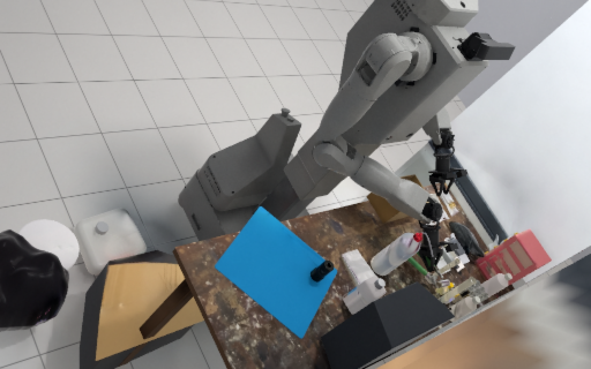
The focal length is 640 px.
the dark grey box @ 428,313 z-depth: 1.9 m
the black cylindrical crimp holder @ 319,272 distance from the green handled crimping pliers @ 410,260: 0.4 m
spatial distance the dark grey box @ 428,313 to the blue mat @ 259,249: 0.6 m
